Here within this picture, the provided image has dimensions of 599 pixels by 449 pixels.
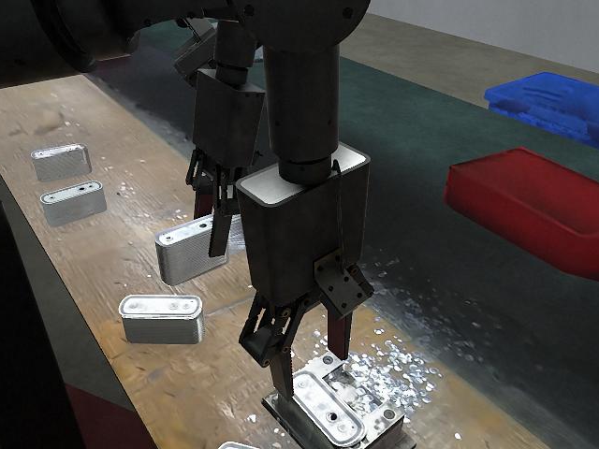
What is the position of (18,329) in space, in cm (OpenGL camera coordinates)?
(-50.3, -18.8, -91.2)

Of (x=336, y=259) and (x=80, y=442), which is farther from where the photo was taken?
(x=80, y=442)

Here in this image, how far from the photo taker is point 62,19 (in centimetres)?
24.2

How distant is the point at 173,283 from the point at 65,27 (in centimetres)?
46.6

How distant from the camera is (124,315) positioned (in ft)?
1.993

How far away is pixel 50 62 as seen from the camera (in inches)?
9.62

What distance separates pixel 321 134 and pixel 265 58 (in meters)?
0.057

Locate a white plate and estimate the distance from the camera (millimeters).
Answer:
[318, 402], 516 millimeters

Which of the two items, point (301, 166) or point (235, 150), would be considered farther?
point (235, 150)

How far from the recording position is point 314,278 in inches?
15.06

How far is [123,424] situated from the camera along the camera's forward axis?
132.6 centimetres

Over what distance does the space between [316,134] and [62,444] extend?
42.66 inches

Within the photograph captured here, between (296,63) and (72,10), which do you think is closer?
(72,10)

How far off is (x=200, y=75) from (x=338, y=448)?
442 millimetres

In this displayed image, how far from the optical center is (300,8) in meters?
0.204

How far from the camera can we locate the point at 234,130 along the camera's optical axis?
1.907 ft

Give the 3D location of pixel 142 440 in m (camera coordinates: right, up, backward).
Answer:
(-0.398, -0.547, -1.290)

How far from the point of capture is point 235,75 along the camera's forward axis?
0.582 metres
